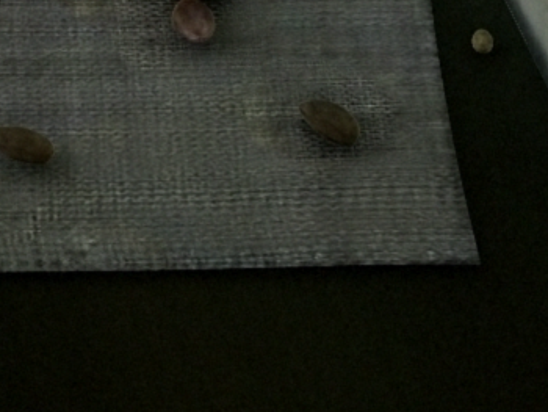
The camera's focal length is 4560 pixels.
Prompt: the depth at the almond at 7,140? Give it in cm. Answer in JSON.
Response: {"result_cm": 117.7}

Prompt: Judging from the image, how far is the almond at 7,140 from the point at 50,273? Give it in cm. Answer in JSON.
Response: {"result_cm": 4.2}

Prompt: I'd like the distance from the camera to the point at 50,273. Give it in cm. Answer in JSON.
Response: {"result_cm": 115.6}

